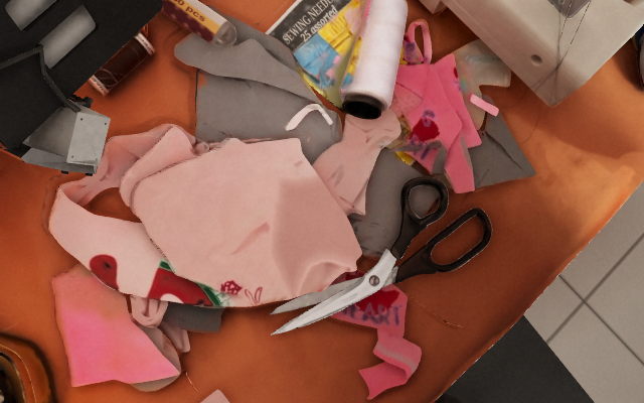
### How far is point (101, 12) to point (367, 47) in mm?
~236 millimetres

### Where along the depth axis is the grey cloth at pixel (247, 72), counting from the camera in mm?
Approximately 538 millimetres.

### need distance the thin pale pink offcut at pixel (325, 115) to the large white thread spool at pixel (369, 74)
Answer in mm.
The distance is about 53 millimetres.

### Tell me the distance from the viewpoint to point (624, 220). Answer in mm.
1445 millimetres, roughly.

### what's the real distance the large pale pink cloth at pixel (204, 244) to the grey fabric scrap at pixel (501, 151)
Answer in mm.
273 millimetres

### What is the distance between the camera and the large pale pink cloth at pixel (204, 244) in mm?
Maybe 500 millimetres.

